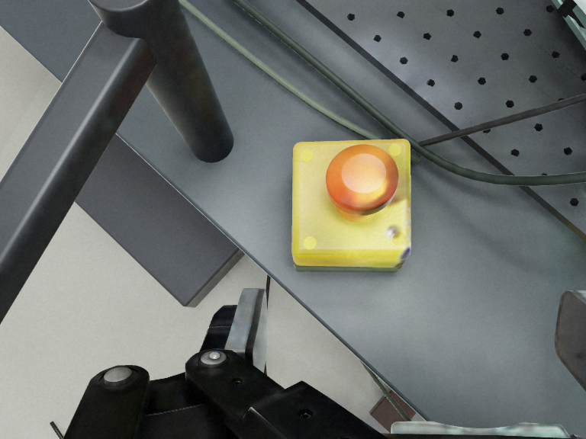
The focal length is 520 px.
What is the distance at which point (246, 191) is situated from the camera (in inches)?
14.58

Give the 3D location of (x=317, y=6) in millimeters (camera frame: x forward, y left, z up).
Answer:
(385, -18, 156)

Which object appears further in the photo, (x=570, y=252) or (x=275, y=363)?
(x=275, y=363)

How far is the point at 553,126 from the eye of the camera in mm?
363

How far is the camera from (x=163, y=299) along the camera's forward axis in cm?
110.9

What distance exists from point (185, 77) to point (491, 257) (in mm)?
234

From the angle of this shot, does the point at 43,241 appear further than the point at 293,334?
No

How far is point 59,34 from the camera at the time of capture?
0.398 meters

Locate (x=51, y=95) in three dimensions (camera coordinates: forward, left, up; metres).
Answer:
(1.207, 0.556, 0.285)

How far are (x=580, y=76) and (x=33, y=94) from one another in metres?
1.174

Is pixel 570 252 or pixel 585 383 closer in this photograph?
pixel 585 383

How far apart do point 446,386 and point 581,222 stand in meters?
0.142

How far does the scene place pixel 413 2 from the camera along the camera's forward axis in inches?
15.09

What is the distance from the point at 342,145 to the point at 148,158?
0.478ft

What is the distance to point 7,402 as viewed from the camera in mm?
1077

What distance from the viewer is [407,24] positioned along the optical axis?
0.380 metres

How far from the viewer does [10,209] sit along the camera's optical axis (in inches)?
7.78

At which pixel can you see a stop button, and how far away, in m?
(355, 213), 0.284 m
